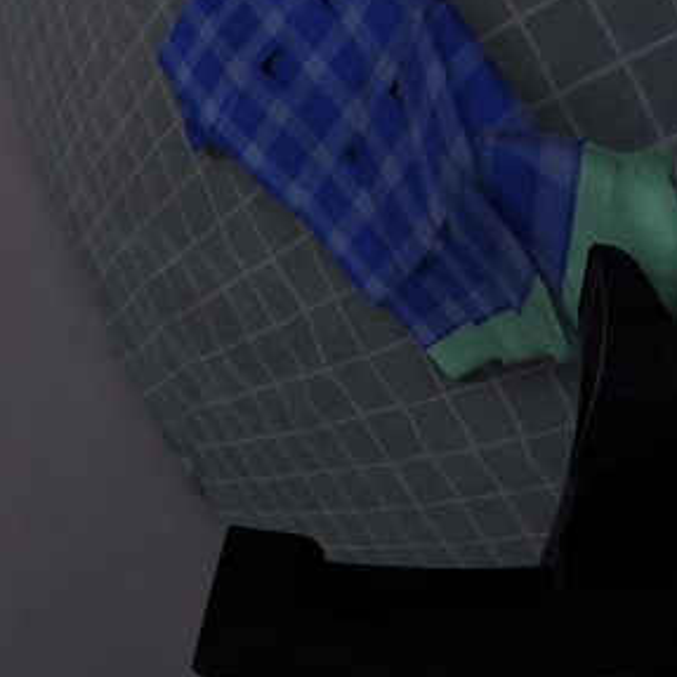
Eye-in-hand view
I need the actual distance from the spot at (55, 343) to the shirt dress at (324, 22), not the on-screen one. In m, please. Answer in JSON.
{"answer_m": 0.488}
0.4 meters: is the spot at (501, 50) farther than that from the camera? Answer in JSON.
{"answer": false}
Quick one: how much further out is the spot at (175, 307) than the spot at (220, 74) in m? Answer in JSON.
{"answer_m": 0.183}
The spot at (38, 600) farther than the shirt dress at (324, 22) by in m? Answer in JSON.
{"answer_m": 0.204}
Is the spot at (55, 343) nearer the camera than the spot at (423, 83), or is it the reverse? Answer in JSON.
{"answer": "spot at (423, 83)"}
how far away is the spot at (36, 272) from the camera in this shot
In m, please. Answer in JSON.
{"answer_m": 0.566}
